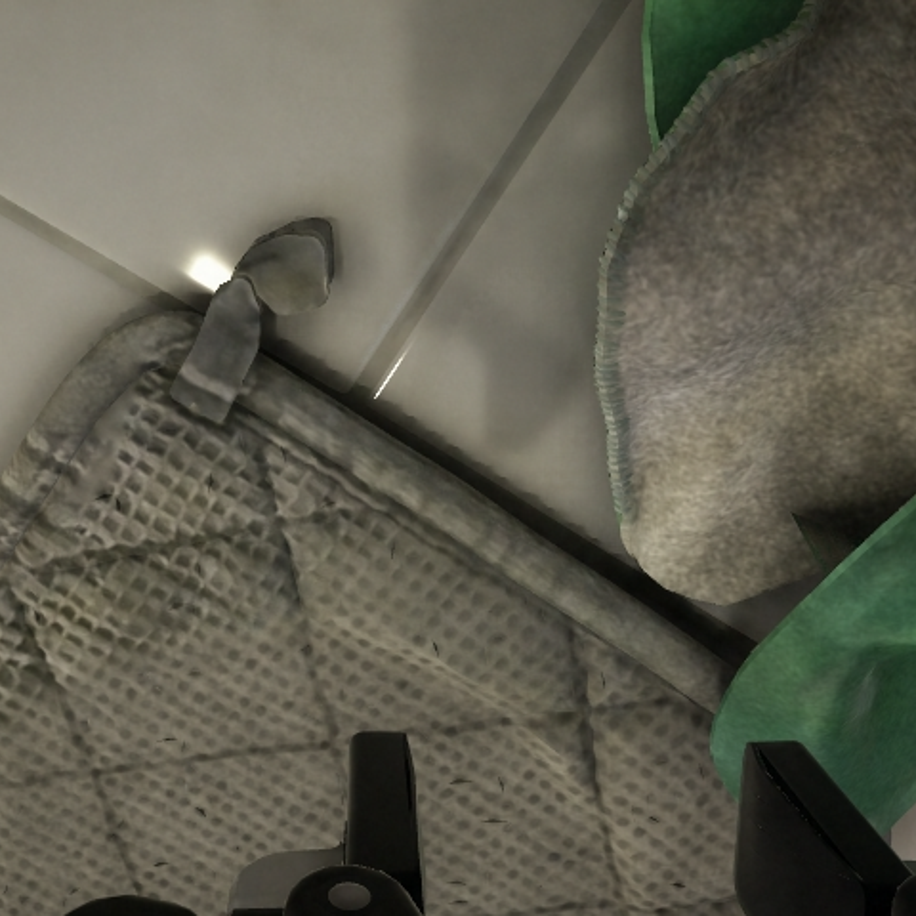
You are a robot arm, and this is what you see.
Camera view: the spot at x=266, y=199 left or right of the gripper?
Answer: left
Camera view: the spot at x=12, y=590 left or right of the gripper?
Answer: left
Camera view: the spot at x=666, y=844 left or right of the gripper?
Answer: right
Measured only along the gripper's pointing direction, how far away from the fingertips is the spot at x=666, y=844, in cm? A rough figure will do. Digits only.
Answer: 7
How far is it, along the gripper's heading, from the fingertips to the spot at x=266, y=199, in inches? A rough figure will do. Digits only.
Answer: 3
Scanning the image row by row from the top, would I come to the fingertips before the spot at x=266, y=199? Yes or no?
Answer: No
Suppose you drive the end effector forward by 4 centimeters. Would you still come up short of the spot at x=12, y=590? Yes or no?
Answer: Yes
